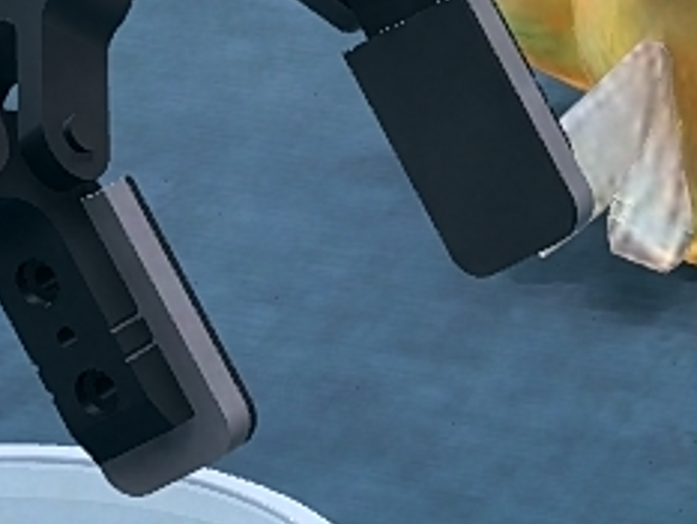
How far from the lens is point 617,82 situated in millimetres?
1187

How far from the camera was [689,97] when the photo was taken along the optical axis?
1194 millimetres

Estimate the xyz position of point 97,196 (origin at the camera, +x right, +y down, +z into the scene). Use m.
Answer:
(-0.032, -0.008, 0.772)

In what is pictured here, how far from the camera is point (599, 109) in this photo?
1187 mm

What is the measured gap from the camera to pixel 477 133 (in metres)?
0.851

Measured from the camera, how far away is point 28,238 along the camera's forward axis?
0.770 metres

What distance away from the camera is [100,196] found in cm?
77.2

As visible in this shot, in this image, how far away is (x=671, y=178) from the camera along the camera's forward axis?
1.181 metres

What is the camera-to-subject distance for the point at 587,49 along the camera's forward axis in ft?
4.014

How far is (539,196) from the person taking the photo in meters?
0.849

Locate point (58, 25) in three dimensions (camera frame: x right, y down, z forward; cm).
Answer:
(-3.7, -3.0, 77.5)

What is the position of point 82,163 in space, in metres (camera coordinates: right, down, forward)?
(-0.034, -0.012, 0.768)
